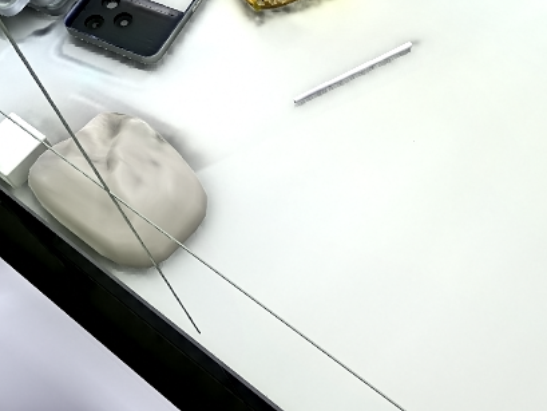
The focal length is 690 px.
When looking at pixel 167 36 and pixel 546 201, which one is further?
pixel 167 36

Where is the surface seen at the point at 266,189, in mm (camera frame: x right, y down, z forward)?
(-4, -11, 457)

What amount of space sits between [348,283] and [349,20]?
20.6cm

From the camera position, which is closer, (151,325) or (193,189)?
(193,189)

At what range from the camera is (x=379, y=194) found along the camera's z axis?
1.468ft

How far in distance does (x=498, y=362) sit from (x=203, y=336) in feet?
0.561

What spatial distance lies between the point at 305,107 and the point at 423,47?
3.83 inches

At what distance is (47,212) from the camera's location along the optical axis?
0.464 meters

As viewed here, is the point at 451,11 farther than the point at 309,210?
Yes

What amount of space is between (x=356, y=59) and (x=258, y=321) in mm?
205

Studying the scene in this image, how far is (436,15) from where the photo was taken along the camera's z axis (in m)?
0.510

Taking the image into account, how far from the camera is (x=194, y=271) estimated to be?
43.5cm

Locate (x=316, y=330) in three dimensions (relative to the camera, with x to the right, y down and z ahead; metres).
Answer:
(0.025, 0.074, 0.411)

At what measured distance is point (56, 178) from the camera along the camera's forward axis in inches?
17.44

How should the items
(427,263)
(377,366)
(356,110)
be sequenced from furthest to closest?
(356,110)
(427,263)
(377,366)

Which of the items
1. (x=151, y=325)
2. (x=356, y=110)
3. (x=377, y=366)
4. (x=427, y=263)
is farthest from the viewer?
(x=151, y=325)

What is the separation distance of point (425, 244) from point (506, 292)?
0.055m

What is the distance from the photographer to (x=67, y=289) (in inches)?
49.54

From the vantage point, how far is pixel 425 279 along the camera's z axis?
419 millimetres

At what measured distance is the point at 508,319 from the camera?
0.403 m

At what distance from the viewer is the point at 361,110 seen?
478mm

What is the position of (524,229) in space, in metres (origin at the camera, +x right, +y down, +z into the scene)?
(0.155, 0.015, 0.427)

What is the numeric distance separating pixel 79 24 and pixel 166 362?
0.767 meters
